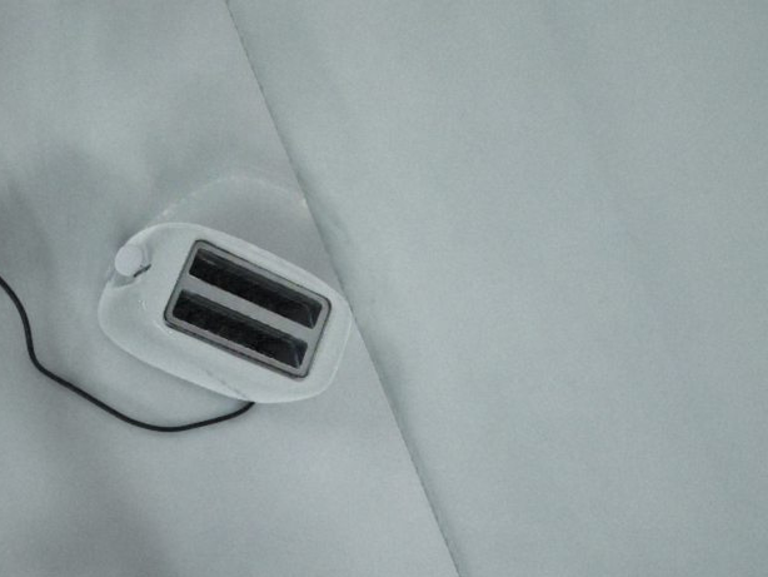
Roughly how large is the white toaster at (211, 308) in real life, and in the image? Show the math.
Real size ≈ 25.5 cm
Opposite edges: (108, 267), (339, 360)
Apparent size = √((339 - 108)² + (360 - 267)²) = 249 px
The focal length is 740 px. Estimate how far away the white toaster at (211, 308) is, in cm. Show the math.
Distance = focal length × real size / apparent size = 740 × 25.5 / 249 = 75.8 cm
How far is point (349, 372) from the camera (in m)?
0.919
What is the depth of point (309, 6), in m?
0.753
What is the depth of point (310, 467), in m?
0.887
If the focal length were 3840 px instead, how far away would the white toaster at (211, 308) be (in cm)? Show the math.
Distance = focal length × real size / apparent size = 3840 × 25.5 / 249 = 393.3 cm
